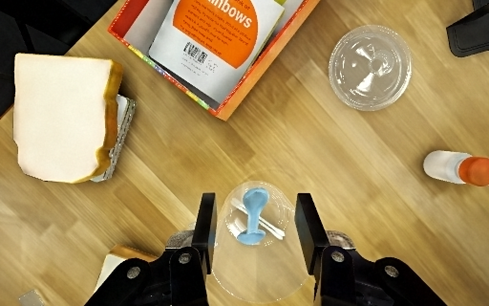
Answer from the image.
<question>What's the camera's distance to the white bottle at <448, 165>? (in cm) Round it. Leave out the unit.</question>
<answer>25</answer>
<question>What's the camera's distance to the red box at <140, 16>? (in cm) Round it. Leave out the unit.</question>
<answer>20</answer>
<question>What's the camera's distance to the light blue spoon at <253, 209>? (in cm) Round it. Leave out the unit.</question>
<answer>19</answer>
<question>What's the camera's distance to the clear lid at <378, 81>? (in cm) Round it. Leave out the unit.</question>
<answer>26</answer>
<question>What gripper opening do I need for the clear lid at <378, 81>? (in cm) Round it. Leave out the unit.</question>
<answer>9</answer>
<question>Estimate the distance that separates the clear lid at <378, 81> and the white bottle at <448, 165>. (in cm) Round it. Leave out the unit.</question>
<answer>11</answer>
